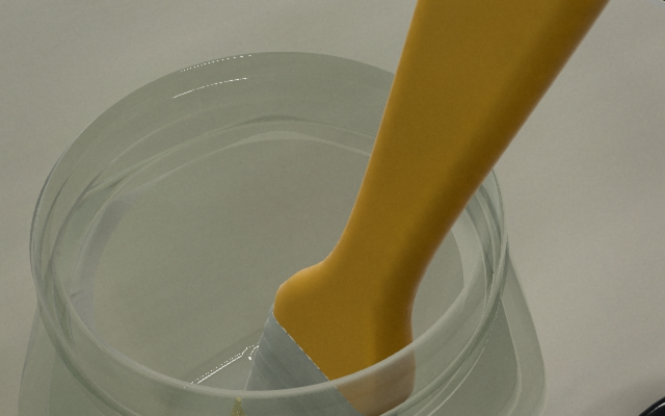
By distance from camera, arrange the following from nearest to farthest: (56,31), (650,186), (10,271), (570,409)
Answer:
(570,409), (10,271), (650,186), (56,31)

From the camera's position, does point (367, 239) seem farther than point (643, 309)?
No

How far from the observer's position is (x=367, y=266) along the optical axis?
2.93 inches

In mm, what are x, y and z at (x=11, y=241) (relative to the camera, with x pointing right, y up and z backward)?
(-97, -10, -190)

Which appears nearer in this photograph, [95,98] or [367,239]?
[367,239]

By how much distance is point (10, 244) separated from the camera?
0.189m

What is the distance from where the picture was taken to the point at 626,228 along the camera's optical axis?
193 millimetres

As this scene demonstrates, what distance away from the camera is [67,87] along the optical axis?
9.37 inches

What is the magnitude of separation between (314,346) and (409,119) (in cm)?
3.7

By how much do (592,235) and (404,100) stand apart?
148mm

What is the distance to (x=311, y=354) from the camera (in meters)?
0.086

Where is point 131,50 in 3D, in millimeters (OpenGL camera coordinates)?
(-81, 64, -253)

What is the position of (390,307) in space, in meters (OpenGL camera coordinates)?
(0.007, -0.012, -0.075)

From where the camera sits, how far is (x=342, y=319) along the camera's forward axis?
0.263 ft

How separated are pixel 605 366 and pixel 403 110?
12.9 cm

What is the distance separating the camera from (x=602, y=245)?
18.9cm

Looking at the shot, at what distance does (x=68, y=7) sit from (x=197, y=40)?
0.065 metres

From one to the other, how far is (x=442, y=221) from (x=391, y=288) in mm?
12

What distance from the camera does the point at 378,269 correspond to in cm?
7.3

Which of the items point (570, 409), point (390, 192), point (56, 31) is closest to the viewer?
point (390, 192)

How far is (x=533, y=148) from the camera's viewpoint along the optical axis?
21.6 cm

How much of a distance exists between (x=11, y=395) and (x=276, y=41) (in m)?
0.163

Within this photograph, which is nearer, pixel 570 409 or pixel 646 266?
pixel 570 409
